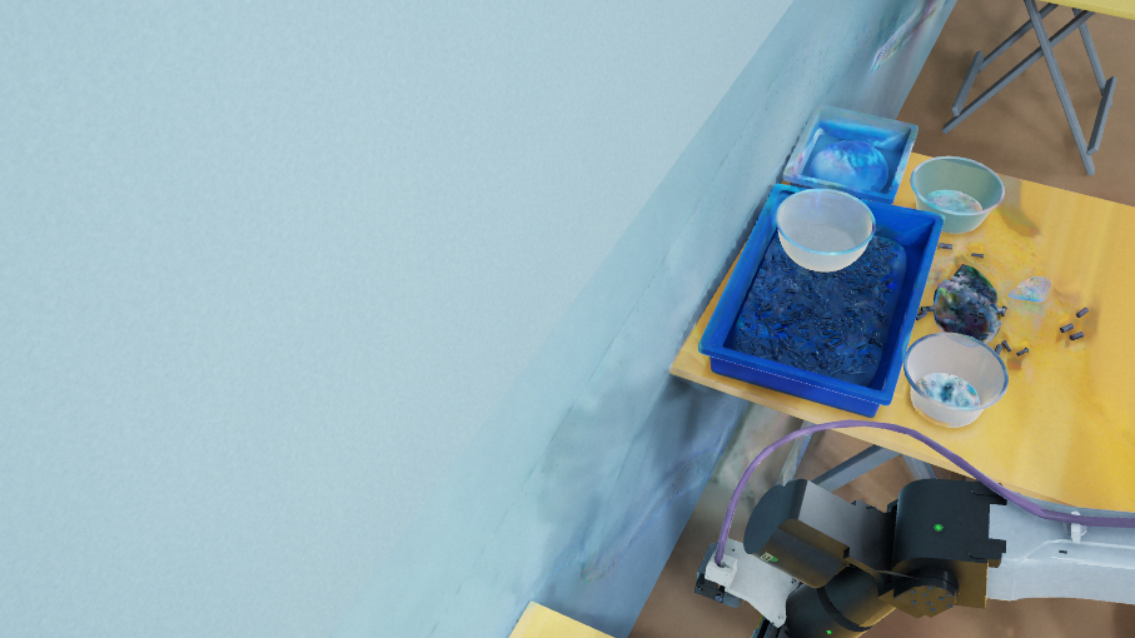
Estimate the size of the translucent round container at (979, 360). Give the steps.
Physical size ≈ 12.5 cm
Edge pixels: (906, 351), (997, 402)
Size in pixels = √((997 − 906)² + (402 − 351)²) = 104 px
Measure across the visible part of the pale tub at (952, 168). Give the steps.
Physical size ≈ 13.3 cm
Edge pixels: (925, 160), (984, 219)
Size in pixels = √((984 − 925)² + (219 − 160)²) = 83 px
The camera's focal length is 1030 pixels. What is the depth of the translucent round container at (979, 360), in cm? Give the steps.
Depth = focal length × physical size ÷ size in pixels = 1030 × 12.5 ÷ 104 = 123.8 cm
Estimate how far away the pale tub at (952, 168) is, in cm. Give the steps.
Depth = focal length × physical size ÷ size in pixels = 1030 × 13.3 ÷ 83 = 165.0 cm
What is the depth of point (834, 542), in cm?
73.2
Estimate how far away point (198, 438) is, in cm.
54.9
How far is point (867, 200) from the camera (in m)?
1.507
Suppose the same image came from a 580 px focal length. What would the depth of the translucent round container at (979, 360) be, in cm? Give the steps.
Depth = focal length × physical size ÷ size in pixels = 580 × 12.5 ÷ 104 = 69.7 cm
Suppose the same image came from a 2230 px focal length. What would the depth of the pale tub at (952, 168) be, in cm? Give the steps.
Depth = focal length × physical size ÷ size in pixels = 2230 × 13.3 ÷ 83 = 357.3 cm
